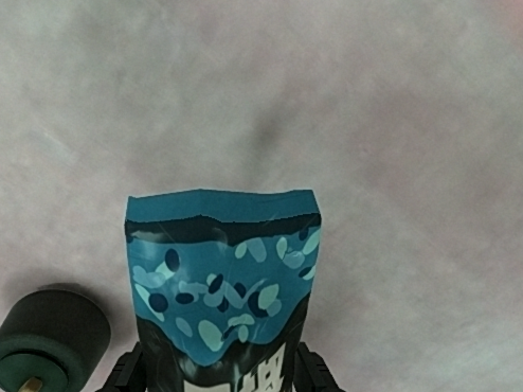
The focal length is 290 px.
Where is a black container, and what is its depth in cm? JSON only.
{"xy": [65, 316], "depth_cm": 25.4}
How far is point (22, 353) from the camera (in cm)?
23.3
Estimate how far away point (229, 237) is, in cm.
12.1
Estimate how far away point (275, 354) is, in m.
0.132
